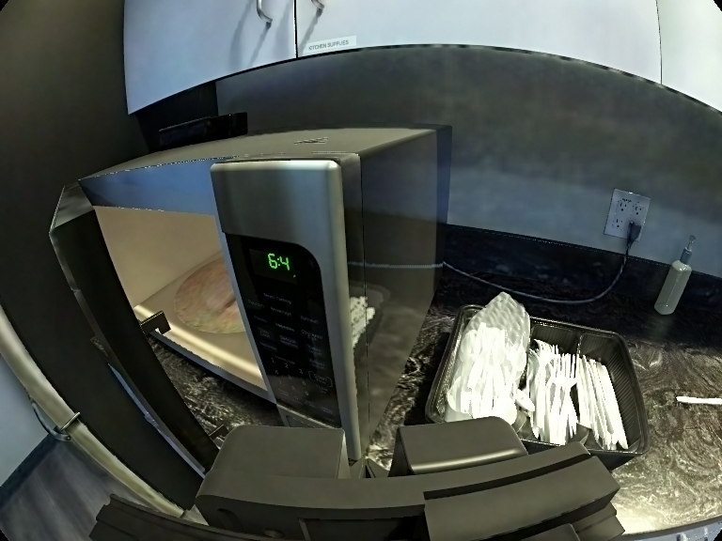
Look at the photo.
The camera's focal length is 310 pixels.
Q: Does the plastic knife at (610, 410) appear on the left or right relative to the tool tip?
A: right
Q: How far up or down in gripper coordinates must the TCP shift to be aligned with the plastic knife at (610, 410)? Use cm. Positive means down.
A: 13.3
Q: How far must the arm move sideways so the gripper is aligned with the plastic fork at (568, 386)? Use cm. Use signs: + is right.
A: 29.6
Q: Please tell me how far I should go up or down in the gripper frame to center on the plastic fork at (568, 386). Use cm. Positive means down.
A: 11.6
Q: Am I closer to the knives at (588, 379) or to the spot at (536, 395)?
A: spot at (536, 395)
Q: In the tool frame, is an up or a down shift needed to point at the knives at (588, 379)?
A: down
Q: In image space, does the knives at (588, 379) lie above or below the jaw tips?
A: above
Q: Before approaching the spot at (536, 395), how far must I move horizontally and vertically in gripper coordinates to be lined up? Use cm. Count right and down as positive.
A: [24.7, 12.9]
